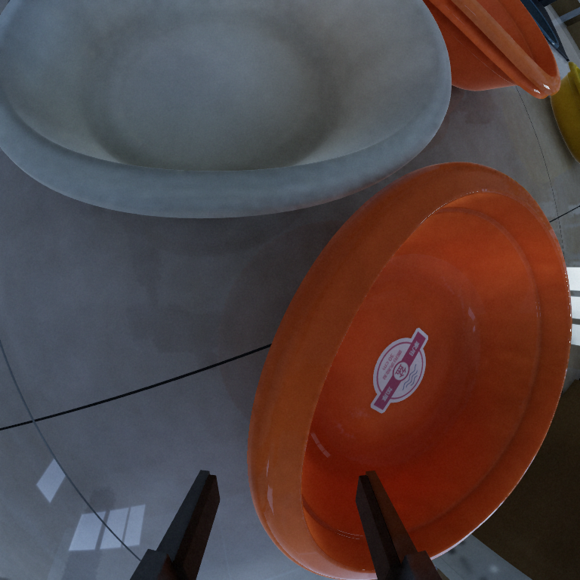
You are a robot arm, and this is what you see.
[request] I'd like to know the distance between the point at (x=120, y=85) and the orange basin at (x=470, y=391). Reply in plain English.
[reply] About 449 millimeters, straight-line.
[request] Taking the point at (x=528, y=370) as the reference, how far behind it is the orange basin at (x=470, y=391) in depth? Reply in plain English.
[reply] That's about 49 millimeters.
[request] Calculate the distance from the point at (x=421, y=481) to the point at (x=444, y=44). Reply in plain English.
[reply] About 366 millimeters.
[request] Depth of the point at (x=444, y=44) from the viewer? Reply in plain English.
[reply] Looks like 124 millimeters.
[request] Identify the one closer to the camera: the point at (x=120, y=85) or the point at (x=414, y=139). Reply in plain English.
[reply] The point at (x=414, y=139), it seems.
